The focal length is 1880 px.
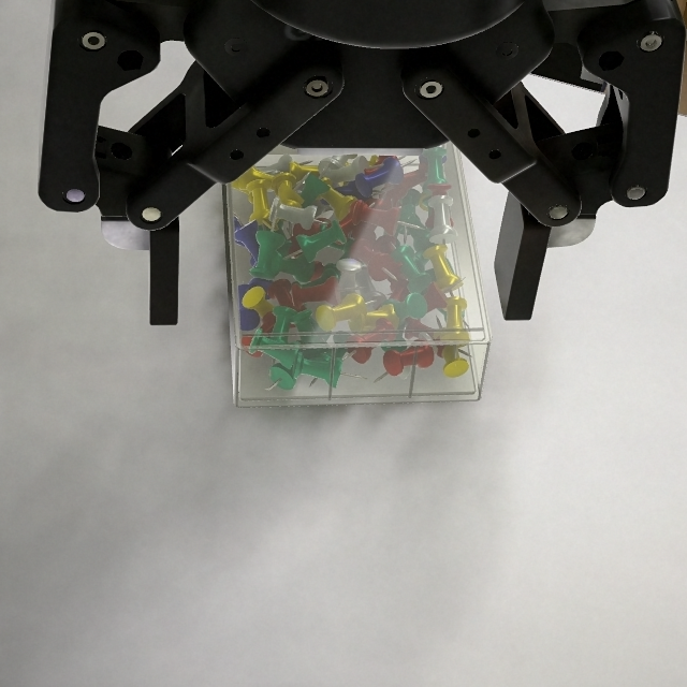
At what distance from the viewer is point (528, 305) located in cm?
48.9

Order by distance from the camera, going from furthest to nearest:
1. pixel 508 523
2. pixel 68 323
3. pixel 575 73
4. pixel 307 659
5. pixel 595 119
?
pixel 575 73, pixel 595 119, pixel 68 323, pixel 508 523, pixel 307 659

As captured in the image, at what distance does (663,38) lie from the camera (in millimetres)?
421

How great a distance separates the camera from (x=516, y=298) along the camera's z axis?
19.16 inches

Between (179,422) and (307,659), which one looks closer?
(307,659)

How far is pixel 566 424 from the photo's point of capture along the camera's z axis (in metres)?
0.513

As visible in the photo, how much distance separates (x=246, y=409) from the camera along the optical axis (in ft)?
1.673

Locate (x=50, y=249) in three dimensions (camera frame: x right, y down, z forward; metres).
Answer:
(-0.085, -0.027, 0.544)

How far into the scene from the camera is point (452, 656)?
0.463 meters

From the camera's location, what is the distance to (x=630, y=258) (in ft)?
1.821

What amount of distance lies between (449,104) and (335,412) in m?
0.116

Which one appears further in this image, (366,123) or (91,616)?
(91,616)

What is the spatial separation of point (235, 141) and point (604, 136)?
0.097m

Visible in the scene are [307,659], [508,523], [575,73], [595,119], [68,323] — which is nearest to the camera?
[307,659]

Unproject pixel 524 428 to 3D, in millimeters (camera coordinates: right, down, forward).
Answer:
(49, 23, 511)

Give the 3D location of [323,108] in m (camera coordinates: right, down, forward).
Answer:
(-0.005, -0.054, 0.431)

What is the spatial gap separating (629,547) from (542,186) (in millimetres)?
101

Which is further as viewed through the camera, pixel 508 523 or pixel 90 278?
pixel 90 278

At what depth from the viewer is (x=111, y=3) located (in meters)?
0.410

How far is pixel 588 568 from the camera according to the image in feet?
1.583

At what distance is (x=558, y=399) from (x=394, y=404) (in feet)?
0.150

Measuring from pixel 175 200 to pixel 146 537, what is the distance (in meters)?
0.091

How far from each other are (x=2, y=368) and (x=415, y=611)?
0.134 metres
